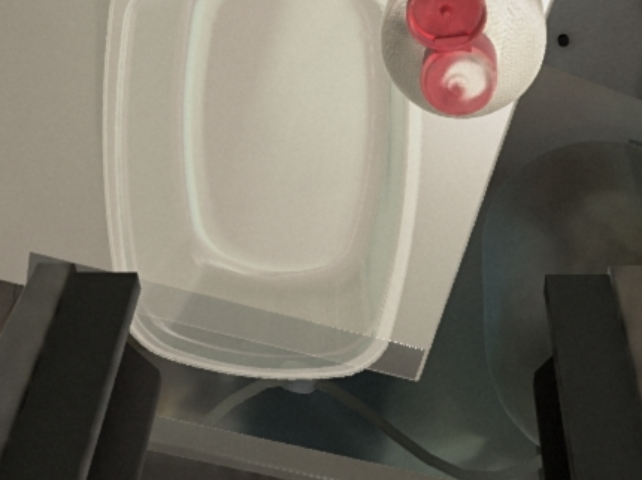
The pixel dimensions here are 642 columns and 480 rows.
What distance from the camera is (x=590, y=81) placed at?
142.9 centimetres

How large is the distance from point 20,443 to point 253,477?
2.255ft

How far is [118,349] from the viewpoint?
117 mm

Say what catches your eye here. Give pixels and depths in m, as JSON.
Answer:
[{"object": "translucent plastic container", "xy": [236, 213], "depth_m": 0.664}]

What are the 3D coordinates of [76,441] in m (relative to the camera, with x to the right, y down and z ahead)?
(-0.024, 0.020, 0.106)

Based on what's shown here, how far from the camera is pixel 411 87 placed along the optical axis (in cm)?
37.7

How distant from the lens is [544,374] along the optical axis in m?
0.129

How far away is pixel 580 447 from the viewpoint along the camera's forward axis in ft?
0.332

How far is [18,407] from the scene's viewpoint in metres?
0.109

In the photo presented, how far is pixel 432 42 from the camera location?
1.110 feet

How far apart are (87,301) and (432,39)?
0.240 metres

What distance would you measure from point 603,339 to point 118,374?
0.058m

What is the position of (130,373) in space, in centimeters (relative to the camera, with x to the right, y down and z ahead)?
(-2.3, 1.6, 13.0)

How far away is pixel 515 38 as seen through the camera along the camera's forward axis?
1.184 feet
